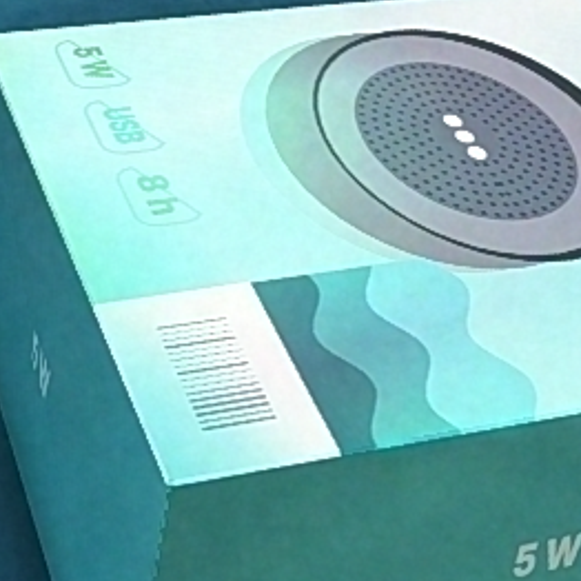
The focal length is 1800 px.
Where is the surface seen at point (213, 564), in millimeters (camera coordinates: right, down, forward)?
(-14, 51, 334)

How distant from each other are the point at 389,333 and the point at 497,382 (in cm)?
2.5

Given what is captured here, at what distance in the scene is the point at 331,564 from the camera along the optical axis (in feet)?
1.132

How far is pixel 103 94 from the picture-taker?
42.2 cm

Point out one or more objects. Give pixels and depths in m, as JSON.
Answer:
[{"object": "teal product box", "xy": [466, 473], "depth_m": 0.343}]

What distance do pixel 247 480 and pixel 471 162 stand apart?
11.8cm

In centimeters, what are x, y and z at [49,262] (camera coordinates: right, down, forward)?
(-5.1, -0.6, 38.8)

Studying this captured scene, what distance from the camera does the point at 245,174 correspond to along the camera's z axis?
1.313 feet

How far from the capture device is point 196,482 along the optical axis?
0.321 meters

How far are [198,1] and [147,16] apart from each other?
0.022 m

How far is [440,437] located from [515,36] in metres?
0.160

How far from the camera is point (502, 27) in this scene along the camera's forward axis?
46.5 cm

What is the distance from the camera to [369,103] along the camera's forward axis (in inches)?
16.89

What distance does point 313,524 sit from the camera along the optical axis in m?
0.337

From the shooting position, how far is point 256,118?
1.376 ft
